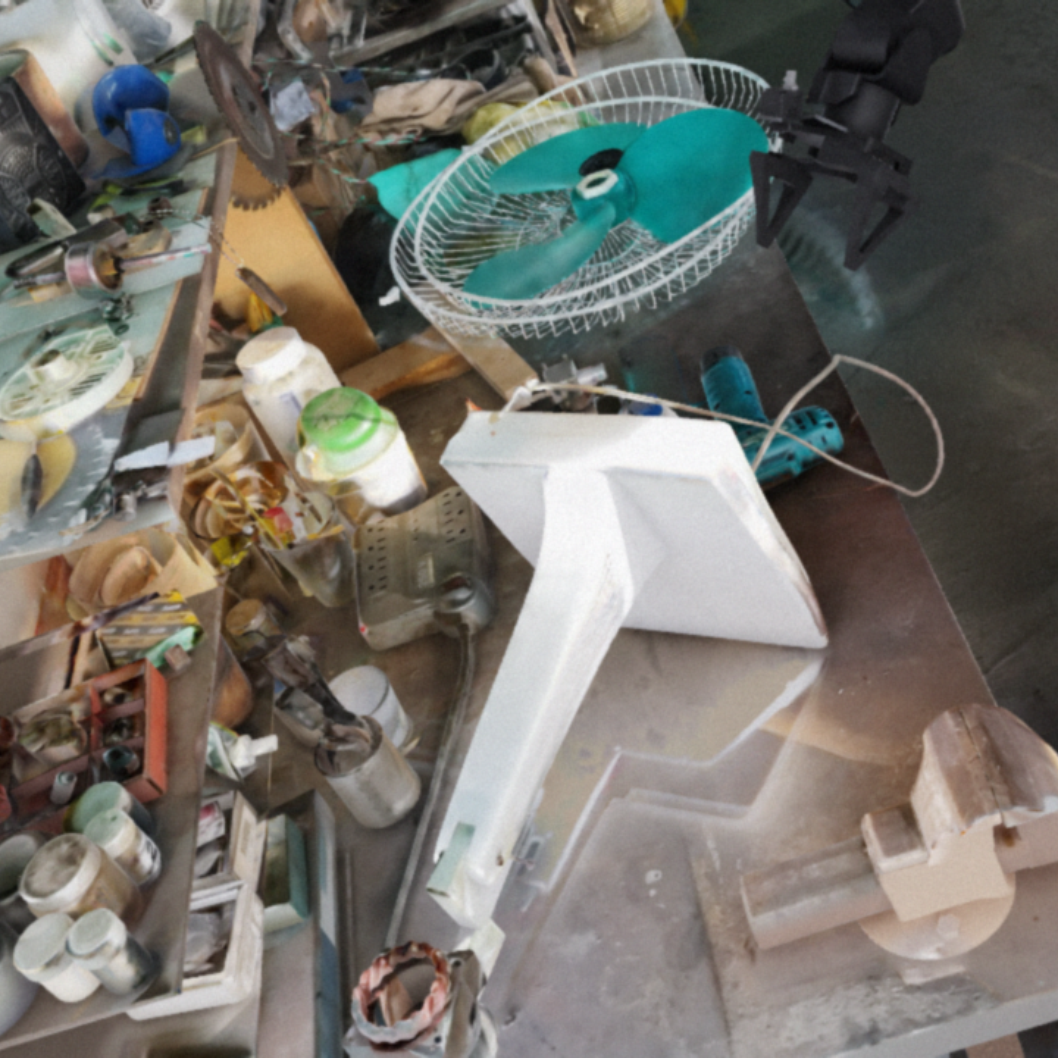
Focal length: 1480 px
<question>Let me know whether the power strip @ column 441, row 550 exceeds 0.2m in width. Answer yes or no.</question>
<answer>No.</answer>
<question>closest to cam between the white fan stand @ column 728, row 559 and the power strip @ column 441, row 550? Use a full sentence.</question>
<answer>Of the white fan stand @ column 728, row 559 and the power strip @ column 441, row 550, the shallower in depth is the white fan stand.</answer>
<question>Distance of the white wire fan cage @ column 692, row 262 from the lens? Use a full sentence.</question>
<answer>Along the camera's viewing axis, the white wire fan cage @ column 692, row 262 is 1.47m out.</answer>
